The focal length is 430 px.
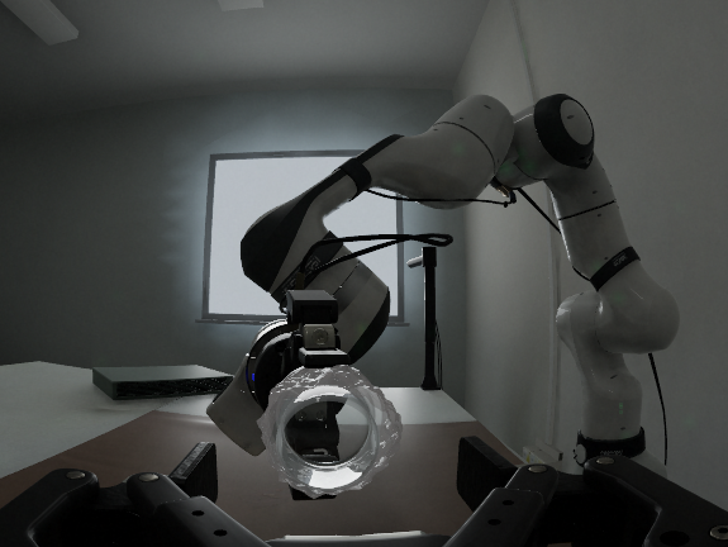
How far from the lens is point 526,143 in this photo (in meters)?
0.57

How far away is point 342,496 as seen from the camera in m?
0.56

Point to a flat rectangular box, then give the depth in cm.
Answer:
(166, 376), 115.1 cm

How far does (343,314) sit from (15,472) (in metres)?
0.55

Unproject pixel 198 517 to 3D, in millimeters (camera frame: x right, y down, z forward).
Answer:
(-29, 46, 68)

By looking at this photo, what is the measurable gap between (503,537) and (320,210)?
0.42 metres

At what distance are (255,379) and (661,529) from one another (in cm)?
29.1

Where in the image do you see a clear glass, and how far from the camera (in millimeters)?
(350,418), 167 millimeters

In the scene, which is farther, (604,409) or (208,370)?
(208,370)

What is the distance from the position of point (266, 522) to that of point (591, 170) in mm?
678

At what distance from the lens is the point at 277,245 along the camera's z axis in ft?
1.39

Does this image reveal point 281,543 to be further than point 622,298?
No

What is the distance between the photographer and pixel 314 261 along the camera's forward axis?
43.2 centimetres

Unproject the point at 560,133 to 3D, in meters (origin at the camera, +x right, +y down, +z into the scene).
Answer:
(0.267, -0.181, 0.518)

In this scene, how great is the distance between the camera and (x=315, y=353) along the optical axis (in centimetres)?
20.7

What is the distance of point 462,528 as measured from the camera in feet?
0.22

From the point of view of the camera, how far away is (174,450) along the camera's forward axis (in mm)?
692

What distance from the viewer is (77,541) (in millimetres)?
74

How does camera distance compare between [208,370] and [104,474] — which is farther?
[208,370]
